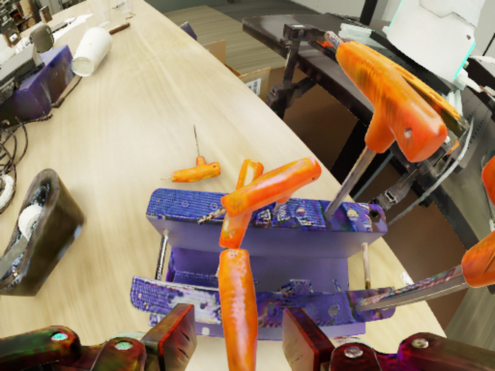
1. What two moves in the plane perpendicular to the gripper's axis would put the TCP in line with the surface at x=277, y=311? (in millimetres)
23 to the right, 15 down
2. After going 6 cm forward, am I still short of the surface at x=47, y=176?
Yep
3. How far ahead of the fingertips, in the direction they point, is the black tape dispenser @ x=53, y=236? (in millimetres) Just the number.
95
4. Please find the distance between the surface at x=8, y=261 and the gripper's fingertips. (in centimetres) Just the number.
26.5
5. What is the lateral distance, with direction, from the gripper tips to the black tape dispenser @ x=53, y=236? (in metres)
0.203 to the left
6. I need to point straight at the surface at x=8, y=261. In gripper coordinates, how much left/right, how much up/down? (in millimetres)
257 to the left, 16 down
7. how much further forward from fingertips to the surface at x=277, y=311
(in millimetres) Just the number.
47
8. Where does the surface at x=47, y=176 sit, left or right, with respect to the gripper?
left
